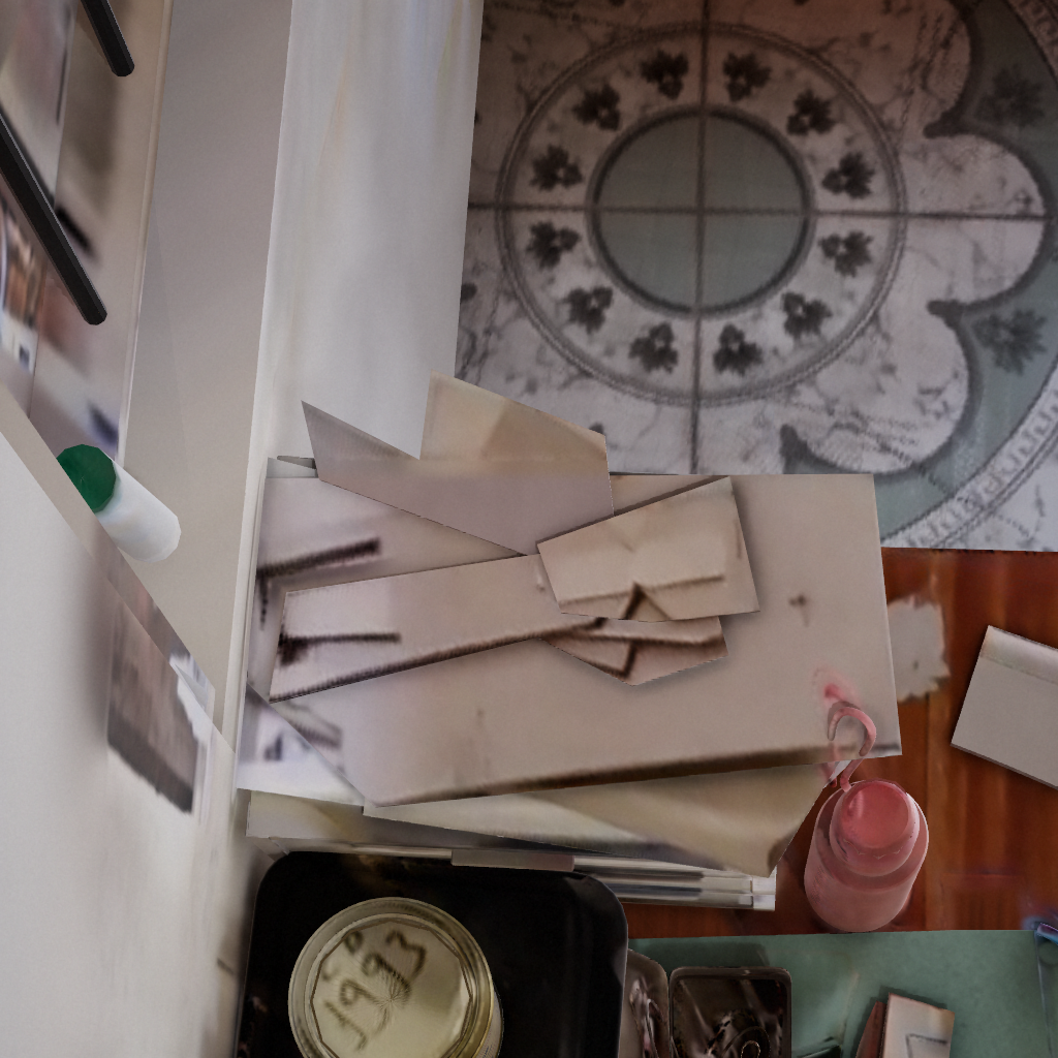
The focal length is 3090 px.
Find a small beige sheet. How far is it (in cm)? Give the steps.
Position in the image: (666, 570)
Edges: (551, 587), (744, 543)
Size in pixels = √((744 - 551)² + (587 - 543)²) = 198 px
Real size ≈ 11.2 cm
Distance = focal length · real size / size in pixels = 3090 · 11.2 / 198 = 174.8 cm
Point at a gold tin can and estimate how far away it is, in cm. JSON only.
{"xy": [484, 1038], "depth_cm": 164.8}
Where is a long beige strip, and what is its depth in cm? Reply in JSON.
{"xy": [394, 641], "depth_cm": 174.9}
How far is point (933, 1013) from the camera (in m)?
1.90
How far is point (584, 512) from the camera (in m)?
1.76
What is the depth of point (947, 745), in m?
1.97
